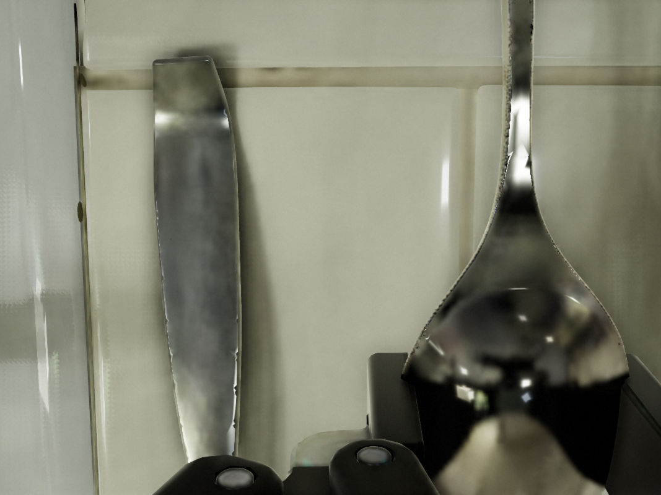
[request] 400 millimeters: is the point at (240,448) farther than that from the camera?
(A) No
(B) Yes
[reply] A
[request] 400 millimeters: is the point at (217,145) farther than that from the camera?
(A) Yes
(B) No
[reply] B
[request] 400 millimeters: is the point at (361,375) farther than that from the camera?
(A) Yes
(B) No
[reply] B
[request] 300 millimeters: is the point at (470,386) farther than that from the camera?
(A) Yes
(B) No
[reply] B
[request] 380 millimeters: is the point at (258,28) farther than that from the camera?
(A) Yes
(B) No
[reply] B
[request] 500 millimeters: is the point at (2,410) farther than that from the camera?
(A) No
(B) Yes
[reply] A
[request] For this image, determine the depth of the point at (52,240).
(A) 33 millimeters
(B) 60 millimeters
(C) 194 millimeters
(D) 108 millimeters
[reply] C
